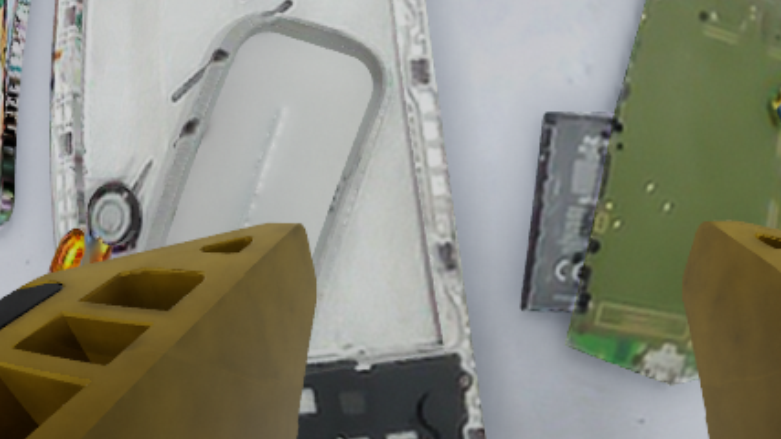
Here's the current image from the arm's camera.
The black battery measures 1.6 centimetres across.
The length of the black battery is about 5.3 centimetres.
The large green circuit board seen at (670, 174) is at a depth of 14.7 centimetres.
